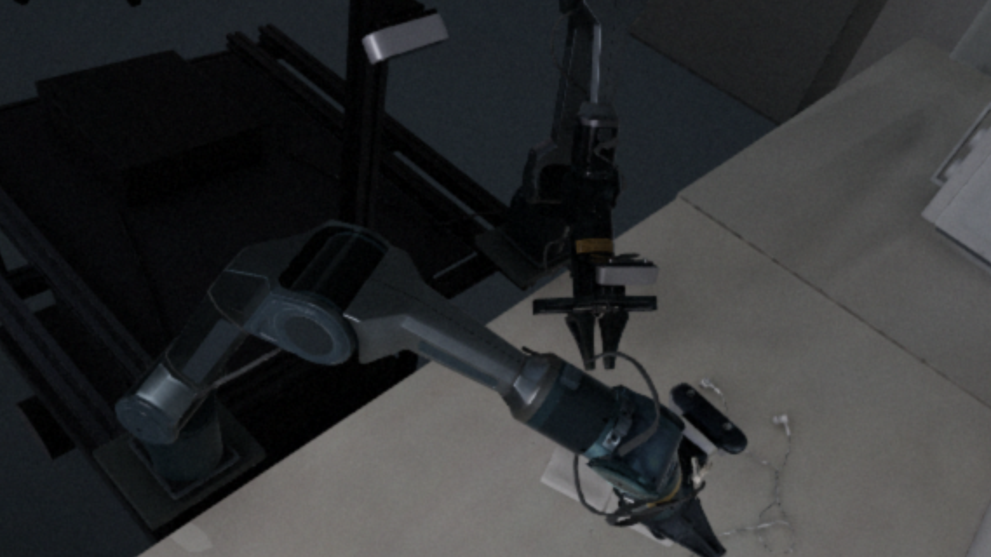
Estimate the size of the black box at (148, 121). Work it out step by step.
True size ~ 24.6 cm
Edges: (73, 147), (227, 96)
Size in the image = sqrt((227 - 73)**2 + (147 - 96)**2) = 162 px
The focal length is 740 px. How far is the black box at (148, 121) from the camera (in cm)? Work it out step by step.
Distance from the camera = focal length * true size / size in the image = 740 * 24.6 / 162 = 112.4 cm
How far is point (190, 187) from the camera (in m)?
1.160
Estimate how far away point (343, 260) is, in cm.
52.9
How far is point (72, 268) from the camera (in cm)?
97.6
